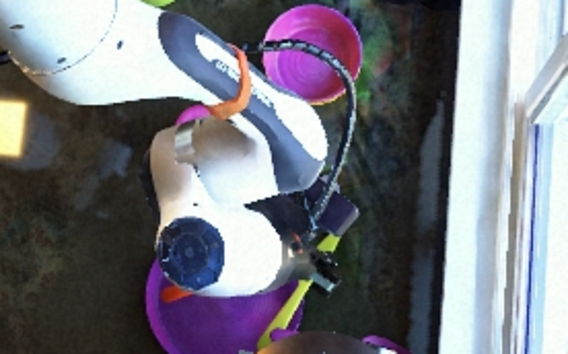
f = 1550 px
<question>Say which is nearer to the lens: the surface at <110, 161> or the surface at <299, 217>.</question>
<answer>the surface at <299, 217></answer>
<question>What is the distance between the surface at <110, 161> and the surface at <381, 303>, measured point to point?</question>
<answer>~1.2 ft</answer>
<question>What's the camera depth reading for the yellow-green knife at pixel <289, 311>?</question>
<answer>~6.0 ft</answer>
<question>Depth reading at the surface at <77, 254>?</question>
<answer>~6.1 ft</answer>
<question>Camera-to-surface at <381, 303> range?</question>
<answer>~6.1 ft</answer>
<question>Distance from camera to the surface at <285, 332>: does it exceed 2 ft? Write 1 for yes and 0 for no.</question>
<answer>1</answer>
